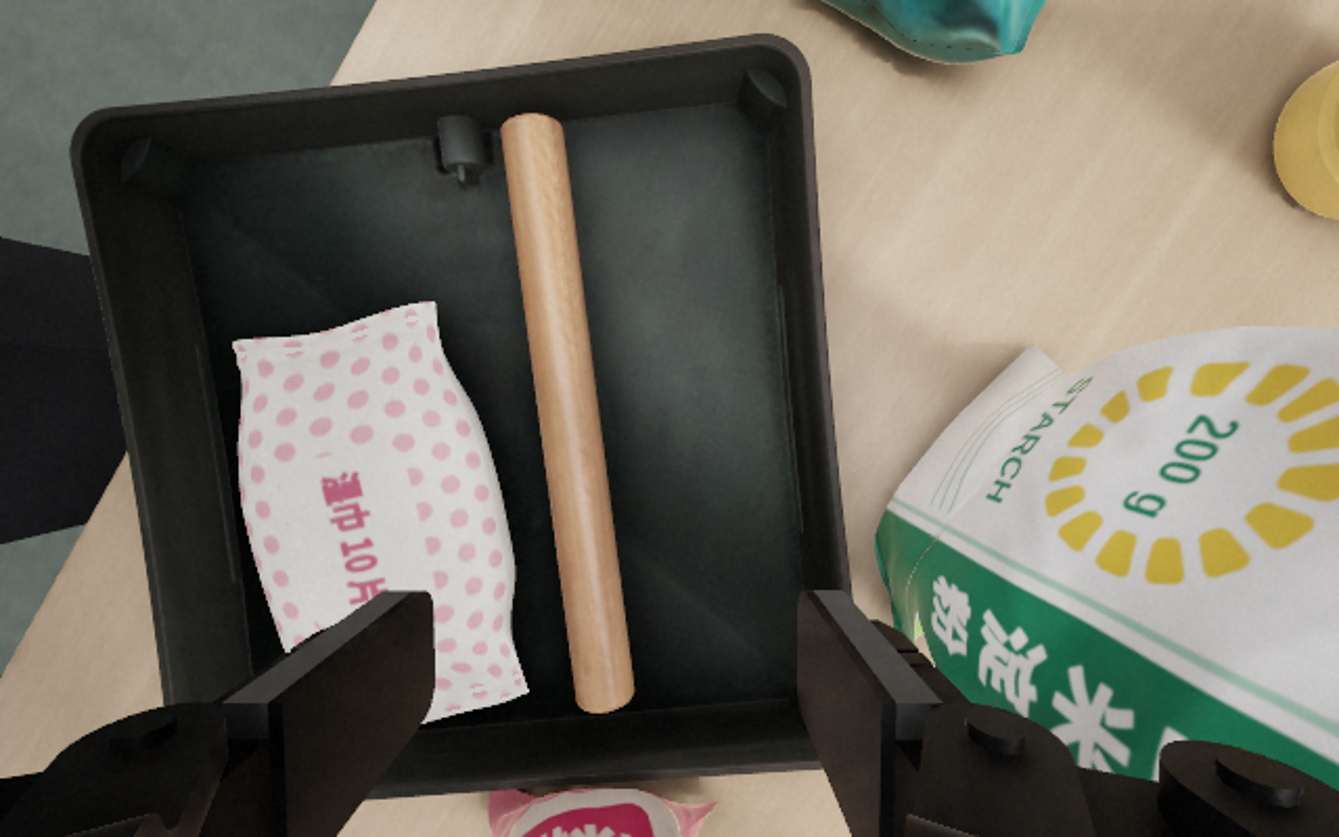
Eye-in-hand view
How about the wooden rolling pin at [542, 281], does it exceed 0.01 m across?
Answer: yep
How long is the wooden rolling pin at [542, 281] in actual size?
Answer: roughly 23.9 cm
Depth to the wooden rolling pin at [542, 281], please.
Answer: roughly 21.8 cm
